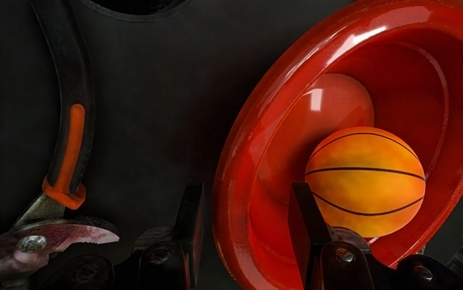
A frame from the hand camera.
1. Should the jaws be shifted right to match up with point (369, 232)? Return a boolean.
True
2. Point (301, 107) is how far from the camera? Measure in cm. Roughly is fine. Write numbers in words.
Eighteen centimetres.
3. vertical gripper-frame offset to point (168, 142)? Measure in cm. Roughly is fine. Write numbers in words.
Up: one centimetre.
